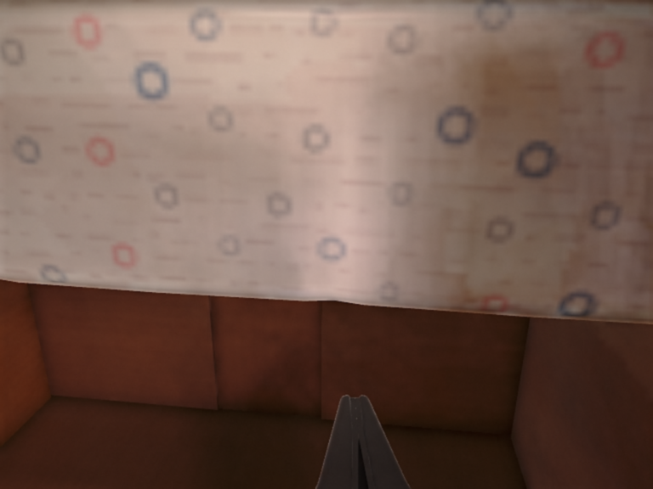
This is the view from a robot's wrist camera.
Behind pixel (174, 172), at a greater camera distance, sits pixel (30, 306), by 20.9cm.
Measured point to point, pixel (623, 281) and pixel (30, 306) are 35.4cm apart.
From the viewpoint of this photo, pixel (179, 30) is 12.4cm away.
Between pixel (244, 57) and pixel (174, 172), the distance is 3.6cm.
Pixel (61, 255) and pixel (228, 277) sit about 5.1cm from each other.
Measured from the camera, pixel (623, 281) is 13.2cm away.
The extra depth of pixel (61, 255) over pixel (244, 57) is 2.5cm.
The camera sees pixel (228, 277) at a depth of 14.6cm.
